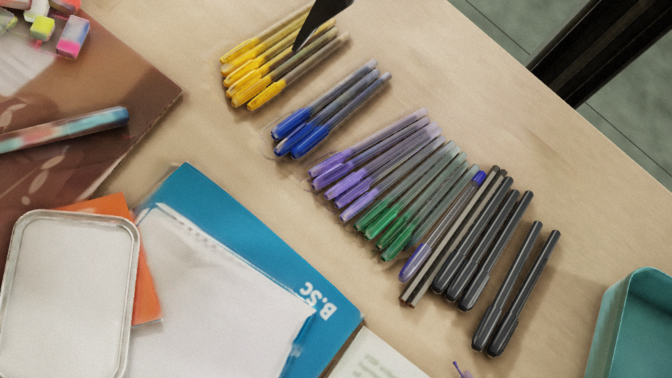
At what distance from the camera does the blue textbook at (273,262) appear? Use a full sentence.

From the lens, the blue textbook at (273,262) is about 57.4 cm away.

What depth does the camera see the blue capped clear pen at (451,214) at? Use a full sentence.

The estimated depth of the blue capped clear pen at (451,214) from the camera is 63.9 cm.

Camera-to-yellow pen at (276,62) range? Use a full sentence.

The distance between the lens and the yellow pen at (276,62) is 65.0 cm.

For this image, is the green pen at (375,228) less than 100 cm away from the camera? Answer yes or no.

Yes.

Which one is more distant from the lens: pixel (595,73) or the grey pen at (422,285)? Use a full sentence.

Comparing the grey pen at (422,285) and pixel (595,73), the more distant object is pixel (595,73).

